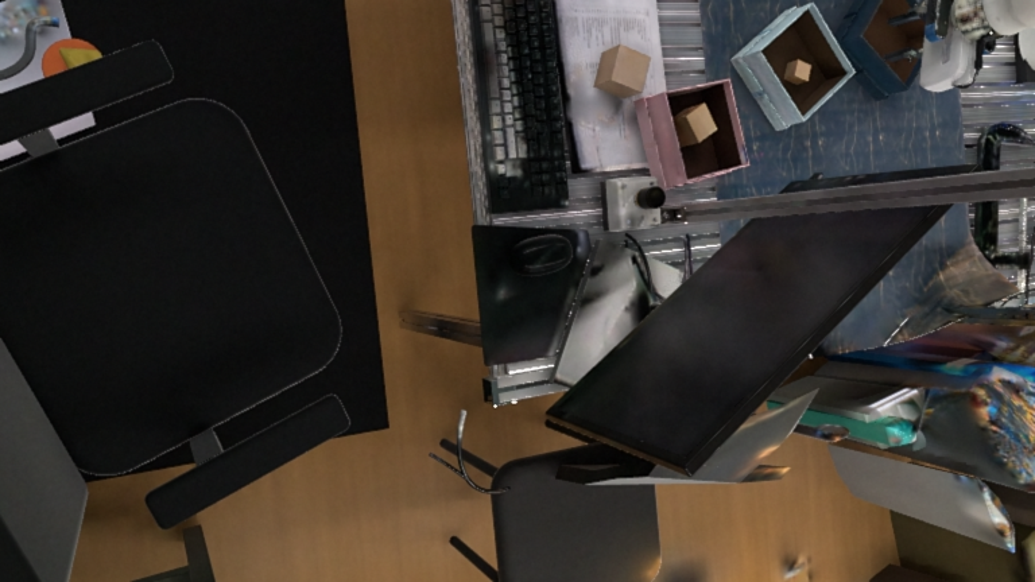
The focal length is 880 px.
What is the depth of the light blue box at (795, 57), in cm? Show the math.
Physical size ≈ 15.6 cm
Edge pixels: (774, 25), (824, 102)
Size in pixels = √((824 - 774)² + (102 - 25)²) = 92 px
Depth = focal length · physical size / size in pixels = 880 · 15.6 / 92 = 149.2 cm
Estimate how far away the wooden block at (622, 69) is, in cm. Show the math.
Physical size ≈ 8.1 cm
Edge pixels: (616, 95), (628, 47)
Size in pixels = √((628 - 616)² + (95 - 47)²) = 49 px
Depth = focal length · physical size / size in pixels = 880 · 8.1 / 49 = 145.5 cm
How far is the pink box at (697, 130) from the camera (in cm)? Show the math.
Physical size ≈ 15.6 cm
Edge pixels: (687, 87), (708, 176)
Size in pixels = √((708 - 687)² + (176 - 87)²) = 91 px
Depth = focal length · physical size / size in pixels = 880 · 15.6 / 91 = 150.9 cm
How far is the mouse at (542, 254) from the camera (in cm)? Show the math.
Physical size ≈ 10.1 cm
Edge pixels: (509, 263), (571, 248)
Size in pixels = √((571 - 509)² + (263 - 248)²) = 64 px
Depth = focal length · physical size / size in pixels = 880 · 10.1 / 64 = 138.9 cm
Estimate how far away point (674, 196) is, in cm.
147.5
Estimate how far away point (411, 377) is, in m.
2.070
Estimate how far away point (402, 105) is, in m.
2.043
